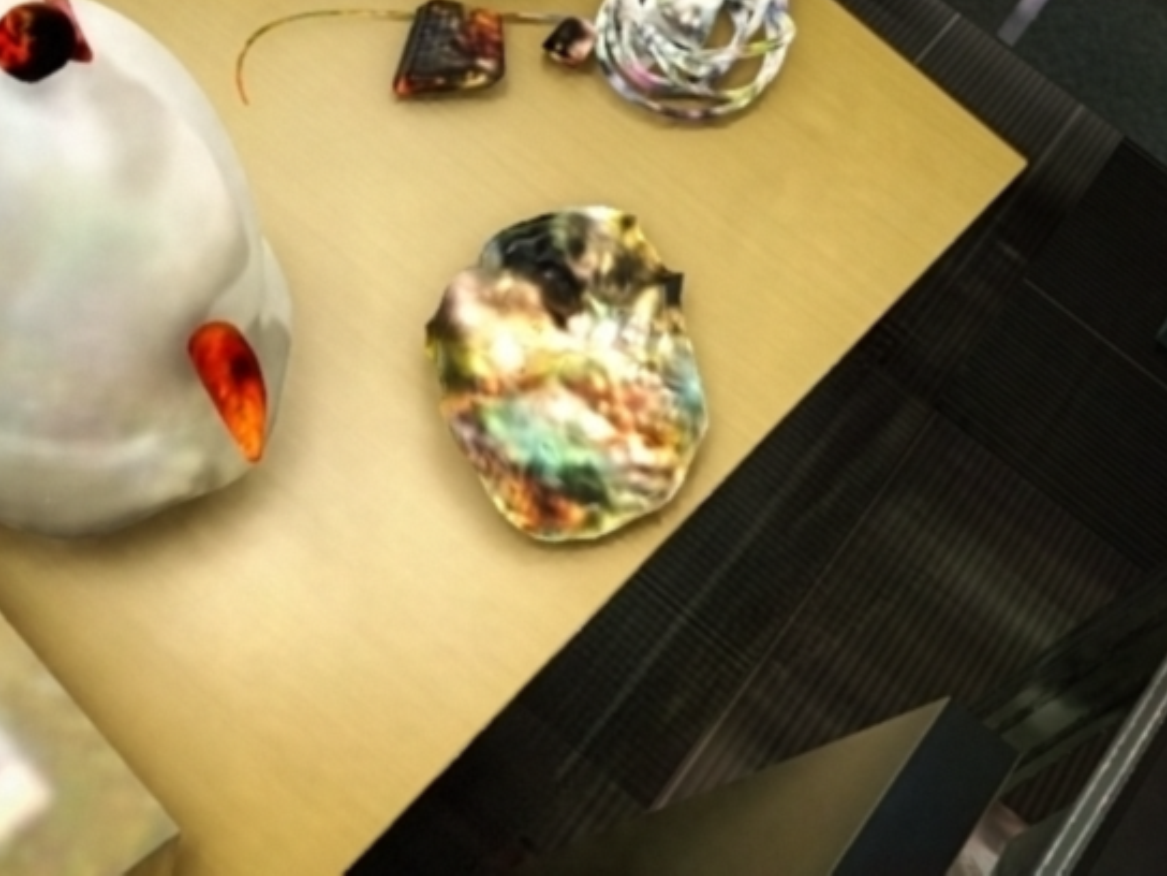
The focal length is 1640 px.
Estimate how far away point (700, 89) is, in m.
0.92
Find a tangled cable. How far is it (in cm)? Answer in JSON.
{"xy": [687, 22], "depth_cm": 92.2}
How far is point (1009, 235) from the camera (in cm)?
203.6
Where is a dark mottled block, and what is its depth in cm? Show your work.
Pixel: (453, 61)
Edge pixels: (403, 46), (503, 46)
Size in the image = 503 - 403 = 100 px
Actual size ≈ 5.4 cm
Depth = focal length · actual size / size in the image = 1640 · 5.4 / 100 = 88.6 cm
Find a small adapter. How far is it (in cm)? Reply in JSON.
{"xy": [573, 44], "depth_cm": 89.3}
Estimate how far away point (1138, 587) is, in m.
1.00
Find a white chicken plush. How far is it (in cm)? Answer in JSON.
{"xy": [131, 366], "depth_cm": 60.4}
